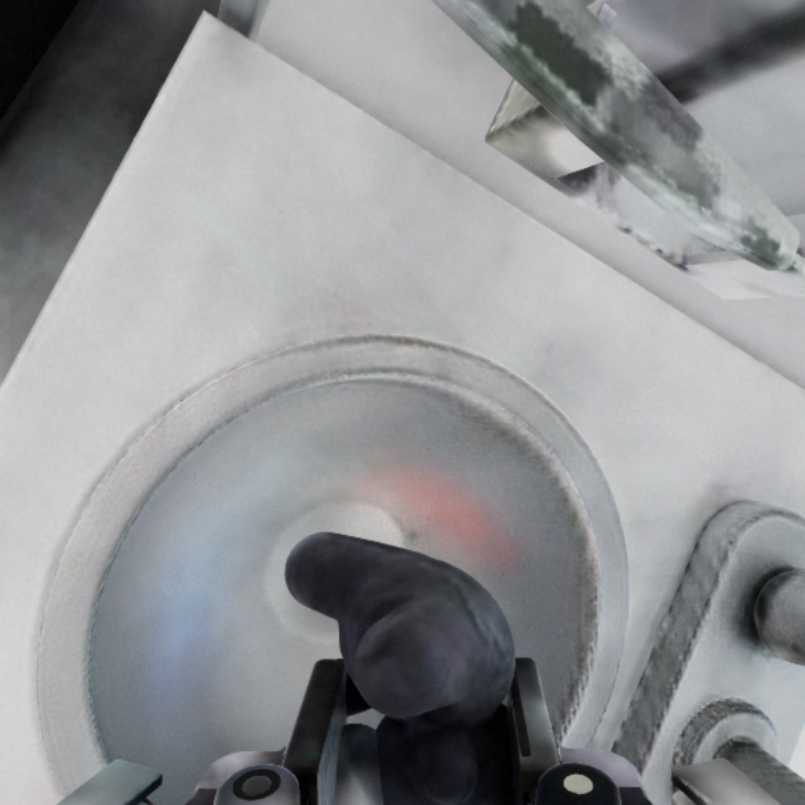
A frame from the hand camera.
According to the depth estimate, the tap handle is 22.2 cm from the camera.
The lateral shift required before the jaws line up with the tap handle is 10.9 cm to the right.
